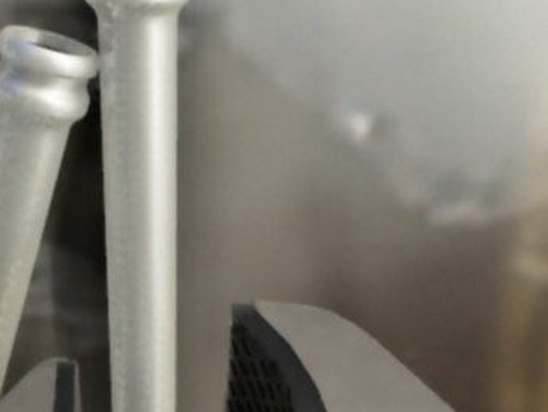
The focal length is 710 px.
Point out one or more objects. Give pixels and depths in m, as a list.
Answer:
- silver rod (140, 149): 0.100 m

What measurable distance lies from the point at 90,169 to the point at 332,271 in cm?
4.5

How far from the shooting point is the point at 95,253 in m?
0.12

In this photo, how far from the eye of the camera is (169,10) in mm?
95

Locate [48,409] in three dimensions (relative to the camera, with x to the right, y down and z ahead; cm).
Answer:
(-2.7, 2.5, 8.2)

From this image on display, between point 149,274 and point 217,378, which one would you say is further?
point 217,378

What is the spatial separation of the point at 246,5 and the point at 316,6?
0.41 inches

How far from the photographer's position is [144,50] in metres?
0.10

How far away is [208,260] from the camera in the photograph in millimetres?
122

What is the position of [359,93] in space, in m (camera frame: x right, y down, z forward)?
(0.013, -0.018, 0.115)

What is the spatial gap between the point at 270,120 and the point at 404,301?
4.1cm

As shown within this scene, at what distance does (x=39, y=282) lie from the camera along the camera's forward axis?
11.9 centimetres

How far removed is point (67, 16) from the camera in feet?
0.34

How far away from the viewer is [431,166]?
4.76 inches

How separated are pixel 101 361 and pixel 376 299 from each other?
5.1 centimetres

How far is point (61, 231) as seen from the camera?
0.12m
